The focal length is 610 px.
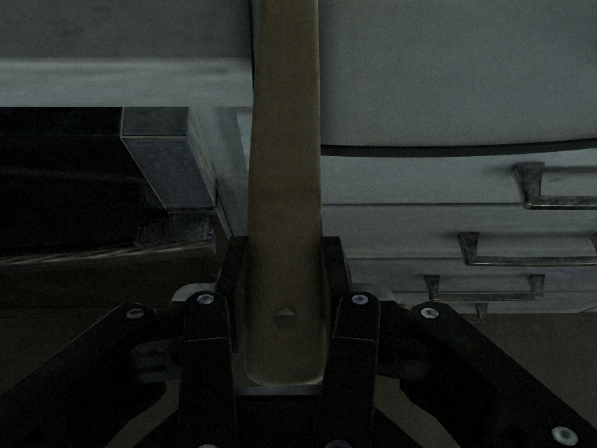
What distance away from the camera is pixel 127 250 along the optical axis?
18.75 inches

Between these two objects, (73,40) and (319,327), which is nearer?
(319,327)

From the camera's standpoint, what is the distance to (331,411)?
12.6cm

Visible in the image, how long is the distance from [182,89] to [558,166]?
0.275 meters

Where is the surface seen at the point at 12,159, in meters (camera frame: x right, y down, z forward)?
(-0.180, -0.040, 0.382)

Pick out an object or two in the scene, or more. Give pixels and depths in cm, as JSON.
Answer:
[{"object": "wooden spatula", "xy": [283, 45], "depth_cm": 23.6}]

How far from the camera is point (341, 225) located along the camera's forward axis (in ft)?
1.821

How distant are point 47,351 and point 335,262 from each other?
110.0 cm

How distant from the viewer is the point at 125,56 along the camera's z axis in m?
0.267

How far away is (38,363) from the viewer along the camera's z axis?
1145 millimetres

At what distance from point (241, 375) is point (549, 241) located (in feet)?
2.279

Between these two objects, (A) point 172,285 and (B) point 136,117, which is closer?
(B) point 136,117

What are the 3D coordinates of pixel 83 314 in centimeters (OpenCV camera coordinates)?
(-34.4, 14.5, 97.4)

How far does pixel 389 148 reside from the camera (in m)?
0.244

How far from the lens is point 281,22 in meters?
0.239

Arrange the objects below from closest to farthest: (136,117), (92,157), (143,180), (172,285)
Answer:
(136,117) → (92,157) → (143,180) → (172,285)

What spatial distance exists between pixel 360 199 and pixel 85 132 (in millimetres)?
221

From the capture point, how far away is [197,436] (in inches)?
4.72
